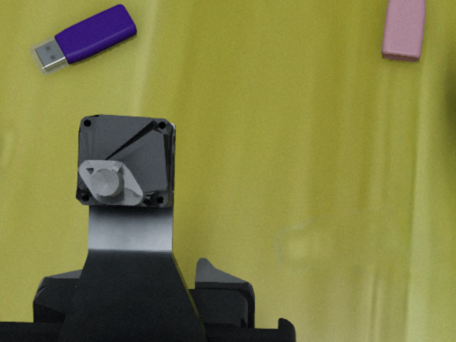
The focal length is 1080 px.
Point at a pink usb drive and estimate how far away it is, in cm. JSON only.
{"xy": [409, 21], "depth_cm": 56.5}
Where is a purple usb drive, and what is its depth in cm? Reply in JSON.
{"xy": [77, 45], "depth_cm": 55.6}
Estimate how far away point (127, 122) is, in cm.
30.2
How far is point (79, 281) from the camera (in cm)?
32.8
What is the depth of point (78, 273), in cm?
38.1
